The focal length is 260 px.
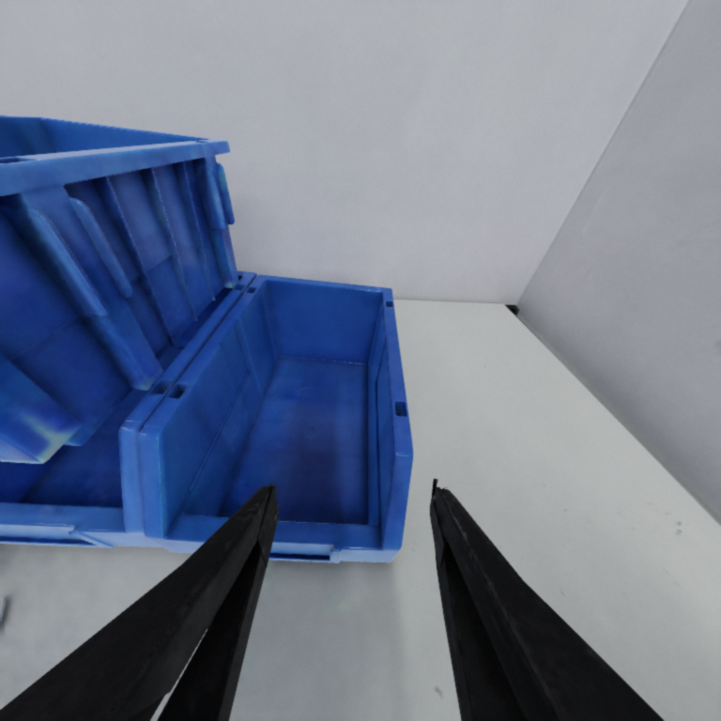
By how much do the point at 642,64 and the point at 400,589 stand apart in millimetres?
659

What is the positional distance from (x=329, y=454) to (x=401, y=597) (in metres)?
0.120

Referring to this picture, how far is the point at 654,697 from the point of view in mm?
162

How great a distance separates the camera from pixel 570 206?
44.2cm

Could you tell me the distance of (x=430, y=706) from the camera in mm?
151

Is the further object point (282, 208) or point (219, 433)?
point (282, 208)

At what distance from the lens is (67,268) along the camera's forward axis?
10.6 cm

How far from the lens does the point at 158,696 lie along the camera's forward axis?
4.1cm

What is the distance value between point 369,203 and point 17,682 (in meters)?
0.540

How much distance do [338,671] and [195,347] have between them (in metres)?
0.229

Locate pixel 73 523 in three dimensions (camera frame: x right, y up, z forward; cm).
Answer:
(-16.8, -9.6, 15.2)

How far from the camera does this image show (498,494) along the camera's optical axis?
248 millimetres

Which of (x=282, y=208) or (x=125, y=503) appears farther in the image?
(x=282, y=208)

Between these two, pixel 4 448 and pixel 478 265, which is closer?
pixel 4 448

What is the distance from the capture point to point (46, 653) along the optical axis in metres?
0.151

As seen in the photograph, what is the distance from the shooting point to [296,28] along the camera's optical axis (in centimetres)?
28.6

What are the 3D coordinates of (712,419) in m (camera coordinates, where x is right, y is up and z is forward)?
(0.387, -0.065, 0.285)
